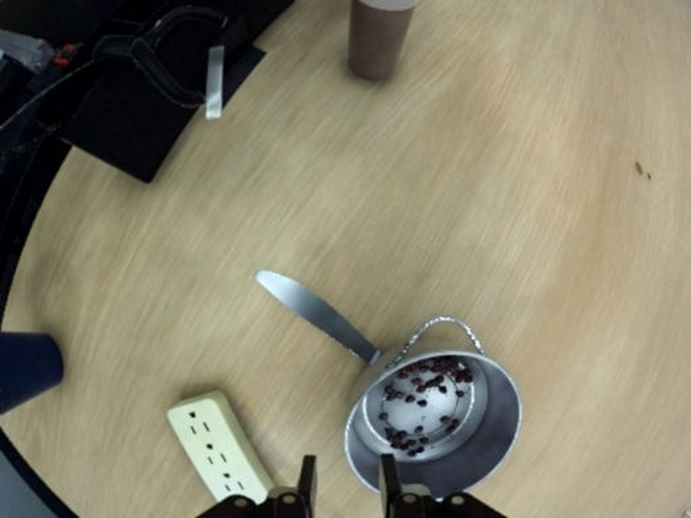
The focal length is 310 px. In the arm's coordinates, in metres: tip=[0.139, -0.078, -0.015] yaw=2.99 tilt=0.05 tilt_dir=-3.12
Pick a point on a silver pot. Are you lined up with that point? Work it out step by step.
Silver pot: at (489, 436)
Going straight down, the gripper lands at: (345, 443)
Error right in the picture ≈ 0.114 m
Error up in the picture ≈ -0.022 m (measured parallel to the ground, though from here the point appears above the landing spot)
Picture right, in the arm's axes = (cos(yaw), sin(yaw)) = (cos(2.99), sin(2.99)) = (-0.989, 0.151)
Picture up, in the arm's axes = (-sin(yaw), cos(yaw)) = (-0.151, -0.989)
Move = error right × picture right + error up × picture up = 0.114 × (-0.989, 0.151) + (-0.022) × (-0.151, -0.989) = (-0.109, 0.039) m
Goal = tip + move = (0.139, -0.078) + (-0.109, 0.039) = (0.030, -0.039) m
Length of the move = √((-0.109)² + 0.039²) = 0.116 m
Lined up (within 0.02 m)? 0.116 ≥ 0.02, so no
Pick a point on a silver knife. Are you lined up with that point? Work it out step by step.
Silver knife: at (315, 309)
Going straight down, the gripper lands at: (345, 443)
Error right in the picture ≈ -0.020 m
Error up in the picture ≈ 0.080 m
Picture right, in the arm's axes = (cos(yaw), sin(yaw)) = (cos(2.99), sin(2.99)) = (-0.989, 0.151)
Picture up, in the arm's axes = (-sin(yaw), cos(yaw)) = (-0.151, -0.989)
Move = error right × picture right + error up × picture up = -0.020 × (-0.989, 0.151) + 0.080 × (-0.151, -0.989) = (0.008, -0.082) m
Goal = tip + move = (0.139, -0.078) + (0.008, -0.082) = (0.147, -0.160) m
Length of the move = √(0.008² + (-0.082)²) = 0.082 m
Lined up (within 0.02 m)? 0.082 ≥ 0.02, so no
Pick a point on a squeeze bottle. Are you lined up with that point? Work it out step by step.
Squeeze bottle: at (382, 26)
Going straight down, the gripper lands at: (345, 443)
Error right in the picture ≈ 0.024 m
Error up in the picture ≈ 0.278 m
Picture right, in the arm's axes = (cos(yaw), sin(yaw)) = (cos(2.99), sin(2.99)) = (-0.989, 0.151)
Picture up, in the arm's axes = (-sin(yaw), cos(yaw)) = (-0.151, -0.989)
Move = error right × picture right + error up × picture up = 0.024 × (-0.989, 0.151) + 0.278 × (-0.151, -0.989) = (-0.066, -0.271) m
Goal = tip + move = (0.139, -0.078) + (-0.066, -0.271) = (0.073, -0.349) m
Length of the move = √((-0.066)² + (-0.271)²) = 0.279 m
Lined up (within 0.02 m)? 0.279 ≥ 0.02, so no
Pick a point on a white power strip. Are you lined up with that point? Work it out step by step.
White power strip: at (215, 421)
Going straight down, the gripper lands at: (345, 443)
Error right in the picture ≈ -0.097 m
Error up in the picture ≈ -0.008 m (measured parallel to the ground, though from here the point appears above the landing spot)
Picture right, in the arm's axes = (cos(yaw), sin(yaw)) = (cos(2.99), sin(2.99)) = (-0.989, 0.151)
Picture up, in the arm's axes = (-sin(yaw), cos(yaw)) = (-0.151, -0.989)
Move = error right × picture right + error up × picture up = -0.097 × (-0.989, 0.151) + (-0.008) × (-0.151, -0.989) = (0.097, -0.007) m
Goal = tip + move = (0.139, -0.078) + (0.097, -0.007) = (0.236, -0.085) m
Length of the move = √(0.097² + (-0.007)²) = 0.097 m
Lined up (within 0.02 m)? 0.097 ≥ 0.02, so no
